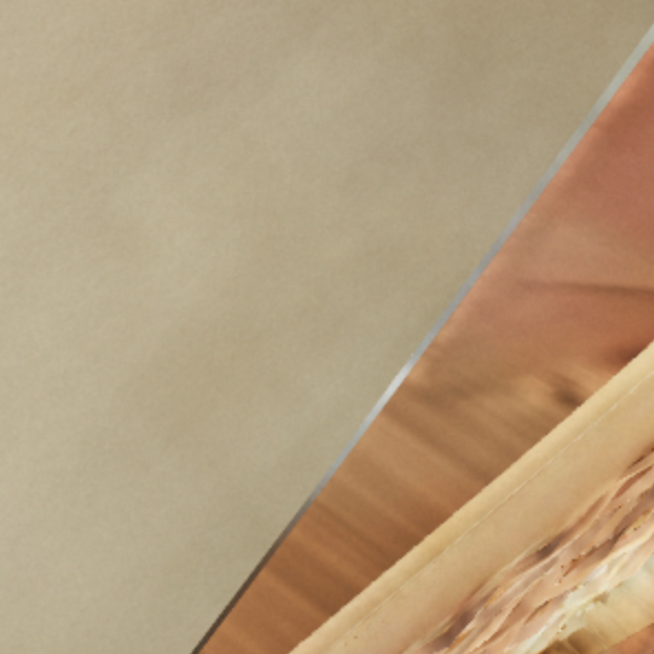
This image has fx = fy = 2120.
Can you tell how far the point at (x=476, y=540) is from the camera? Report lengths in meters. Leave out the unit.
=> 0.6
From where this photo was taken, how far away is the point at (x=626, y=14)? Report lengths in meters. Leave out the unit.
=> 1.7
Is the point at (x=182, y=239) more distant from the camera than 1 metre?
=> yes
